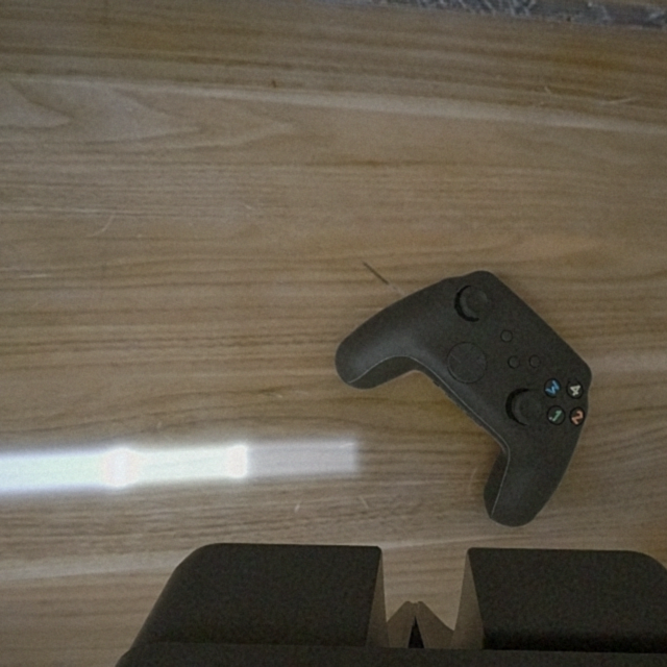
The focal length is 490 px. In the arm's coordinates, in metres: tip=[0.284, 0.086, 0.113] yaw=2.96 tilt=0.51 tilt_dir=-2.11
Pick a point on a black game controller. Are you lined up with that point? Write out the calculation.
Black game controller: at (529, 400)
Going straight down, the gripper lands at: (363, 495)
Gap right in the image ≈ 0.085 m
Gap up in the image ≈ 0.060 m
Image right, in the arm's axes = (cos(yaw), sin(yaw)) = (cos(2.96), sin(2.96)) = (-0.984, 0.181)
Image up, in the arm's axes = (-sin(yaw), cos(yaw)) = (-0.181, -0.984)
Move = gap right × image right + gap up × image up = 0.085 × (-0.984, 0.181) + 0.060 × (-0.181, -0.984) = (-0.095, -0.044) m
Goal = tip + move = (0.284, 0.086) + (-0.095, -0.044) = (0.189, 0.042) m
Distance to move = √((-0.095)² + (-0.044)²) = 0.105 m
Lined up (within 0.02 m)? 0.105 ≥ 0.02, so no
